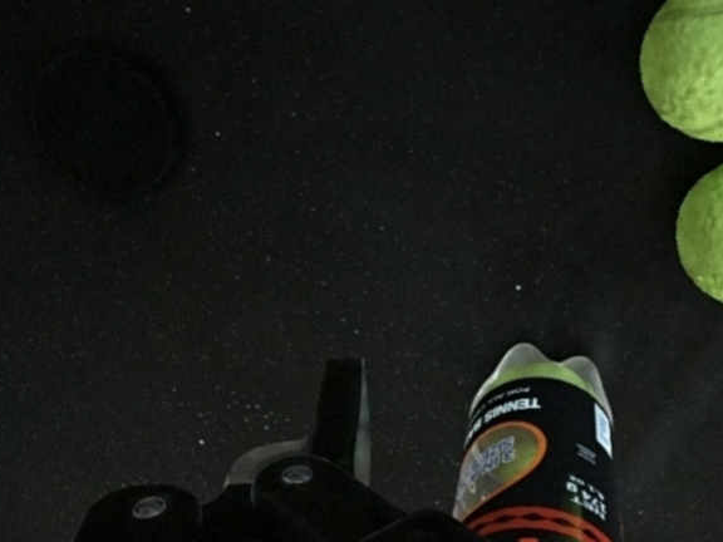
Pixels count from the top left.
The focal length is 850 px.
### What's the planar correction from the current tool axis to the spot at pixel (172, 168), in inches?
To line the gripper up with the spot at pixel (172, 168) in its own frame, it should move 6.4 inches left and 0.8 inches down.

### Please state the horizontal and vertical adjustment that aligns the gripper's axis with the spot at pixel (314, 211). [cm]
The sideways and vertical offset from the gripper's axis to the spot at pixel (314, 211) is 8.8 centimetres left and 4.2 centimetres down.

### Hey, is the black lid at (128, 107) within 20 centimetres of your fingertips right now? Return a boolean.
False

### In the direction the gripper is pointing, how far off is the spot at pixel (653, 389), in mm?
Roughly 267 millimetres ahead of the tips.

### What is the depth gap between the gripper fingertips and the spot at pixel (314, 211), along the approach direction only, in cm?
Approx. 28.6 centimetres.

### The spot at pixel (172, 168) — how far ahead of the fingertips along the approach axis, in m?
Still 0.296 metres.

